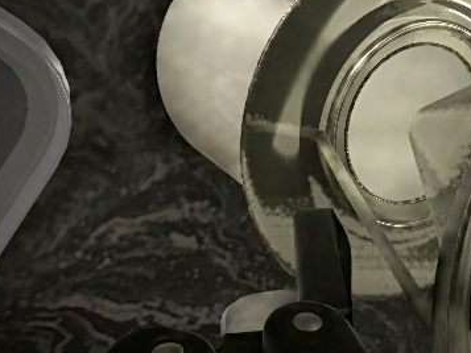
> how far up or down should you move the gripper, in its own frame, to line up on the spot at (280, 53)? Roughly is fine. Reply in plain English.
You'd move 3 cm up.
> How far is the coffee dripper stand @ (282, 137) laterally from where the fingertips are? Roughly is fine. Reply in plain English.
3 cm left or so.
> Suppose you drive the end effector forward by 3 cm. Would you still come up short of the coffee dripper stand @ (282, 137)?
Yes
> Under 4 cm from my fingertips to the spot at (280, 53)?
No
